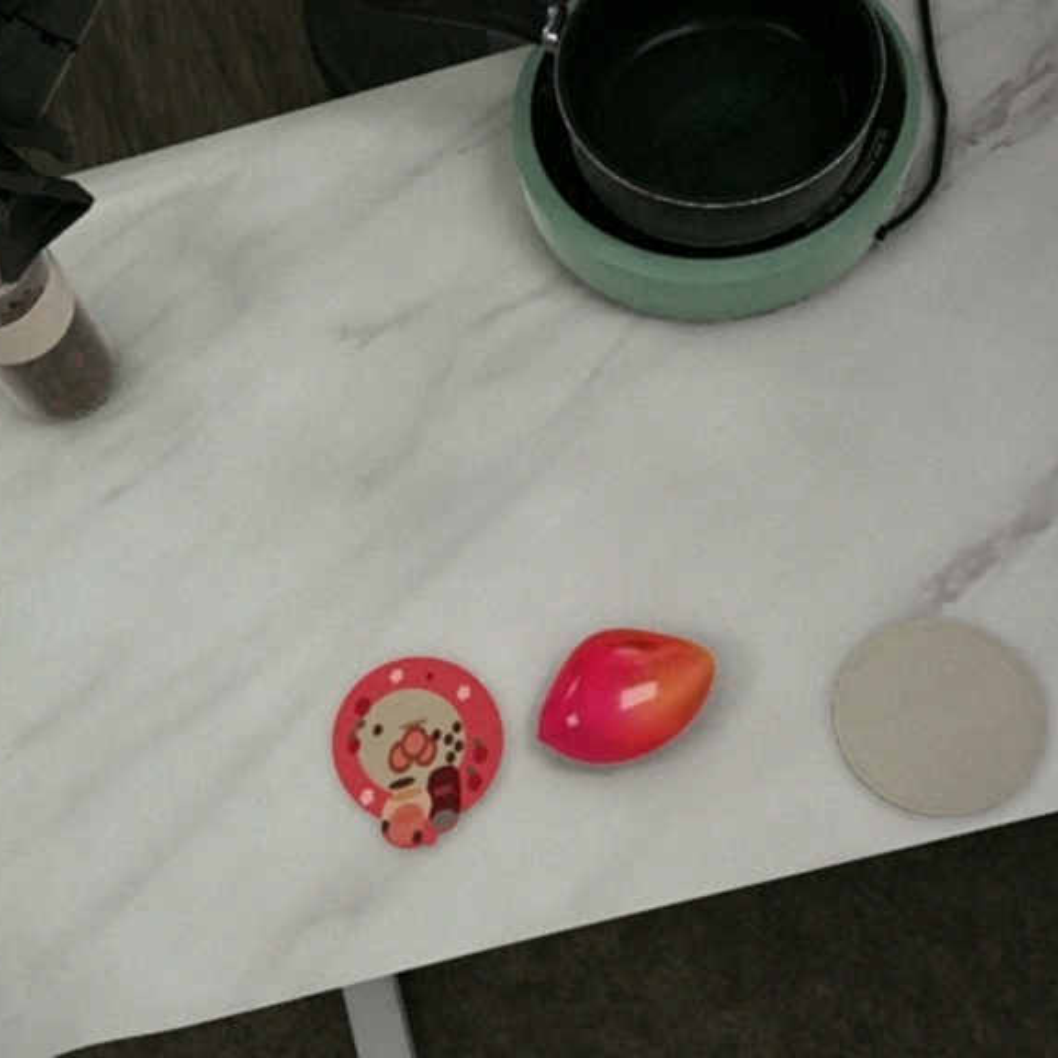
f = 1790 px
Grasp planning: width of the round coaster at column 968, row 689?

Somewhere near 12.4 centimeters.

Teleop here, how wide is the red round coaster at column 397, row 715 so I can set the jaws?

It measures about 11.0 centimeters.

